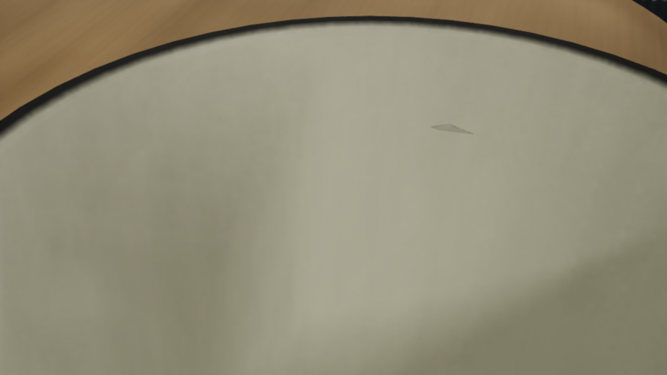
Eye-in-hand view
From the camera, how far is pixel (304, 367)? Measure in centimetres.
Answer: ~12.6 cm.
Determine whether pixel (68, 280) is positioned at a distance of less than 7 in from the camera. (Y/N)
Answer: Y.
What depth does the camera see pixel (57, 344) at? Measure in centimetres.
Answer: ~8.2 cm.
